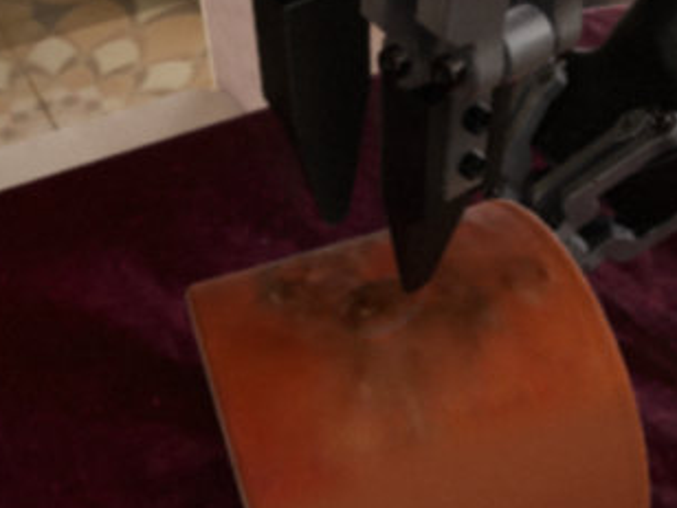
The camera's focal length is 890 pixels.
Who's closer to the camera, the orange clay pot at 471,487 or the spot at 425,91?
spot at 425,91

What's the 3D distance the orange clay pot at 471,487 to the spot at 425,91 in cm? Digits only.
9.9

From the camera's point of view, which is nearer: the spot at 53,458 or the spot at 649,286?
spot at 53,458

